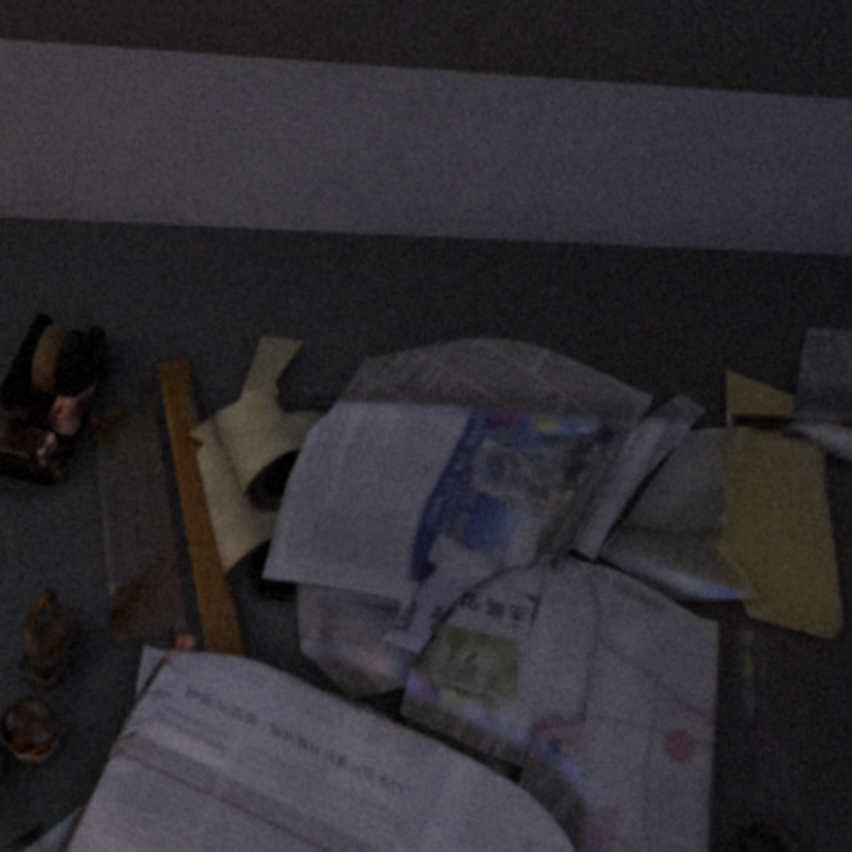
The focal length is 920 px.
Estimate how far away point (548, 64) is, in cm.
82.0
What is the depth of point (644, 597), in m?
0.739
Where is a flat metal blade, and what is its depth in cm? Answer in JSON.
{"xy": [139, 614], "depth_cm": 71.5}
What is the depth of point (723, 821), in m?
0.687
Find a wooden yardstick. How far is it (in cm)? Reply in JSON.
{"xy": [207, 571], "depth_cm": 73.4}
